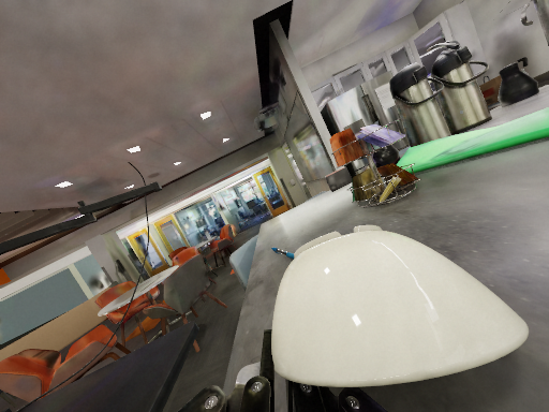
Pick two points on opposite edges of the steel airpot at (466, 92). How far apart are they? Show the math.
True size ≈ 39.2 cm
Edges: (449, 40), (477, 126)
Size in the image = sqrt((477 - 449)^2 + (126 - 40)^2) = 90 px
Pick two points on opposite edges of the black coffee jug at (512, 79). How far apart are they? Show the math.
True size ≈ 18.6 cm
Edges: (507, 66), (521, 100)
Size in the image = sqrt((521 - 507)^2 + (100 - 66)^2) = 37 px
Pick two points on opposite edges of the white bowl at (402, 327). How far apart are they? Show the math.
True size ≈ 6.5 cm
Edges: (399, 233), (399, 383)
Size in the image = 383 - 233 = 150 px
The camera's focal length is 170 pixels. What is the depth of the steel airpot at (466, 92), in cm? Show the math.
Depth = focal length * true size / size in the image = 170 * 39.2 / 90 = 74.0 cm
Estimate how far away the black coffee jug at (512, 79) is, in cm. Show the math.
Depth = focal length * true size / size in the image = 170 * 18.6 / 37 = 85.5 cm
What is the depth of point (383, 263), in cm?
7.8
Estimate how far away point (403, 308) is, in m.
0.063
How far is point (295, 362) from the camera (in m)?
0.074
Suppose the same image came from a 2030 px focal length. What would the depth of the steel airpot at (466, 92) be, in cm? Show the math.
Depth = focal length * true size / size in the image = 2030 * 39.2 / 90 = 884.2 cm
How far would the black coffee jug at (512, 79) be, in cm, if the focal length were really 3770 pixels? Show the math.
Depth = focal length * true size / size in the image = 3770 * 18.6 / 37 = 1895.2 cm
